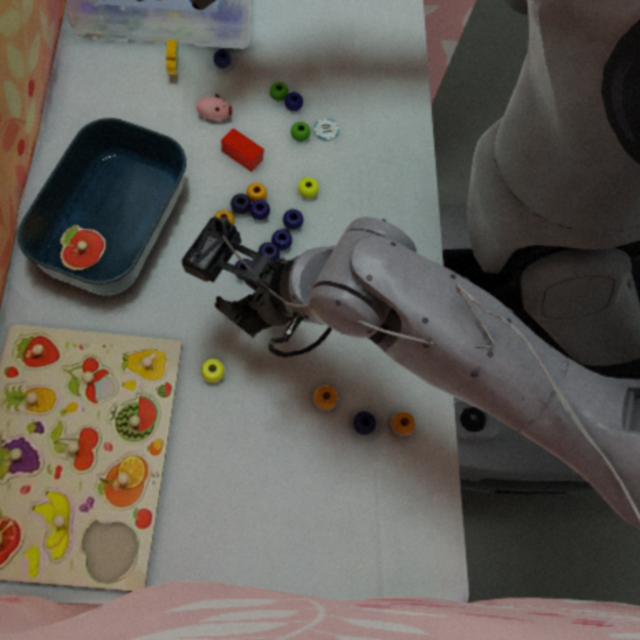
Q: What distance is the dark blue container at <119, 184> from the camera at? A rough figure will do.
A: about 95cm
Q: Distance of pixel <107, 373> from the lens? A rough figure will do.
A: about 85cm
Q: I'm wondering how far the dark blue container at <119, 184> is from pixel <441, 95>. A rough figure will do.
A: about 136cm
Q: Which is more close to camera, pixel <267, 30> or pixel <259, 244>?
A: pixel <259, 244>
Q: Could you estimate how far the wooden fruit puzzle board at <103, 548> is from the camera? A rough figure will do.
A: about 78cm
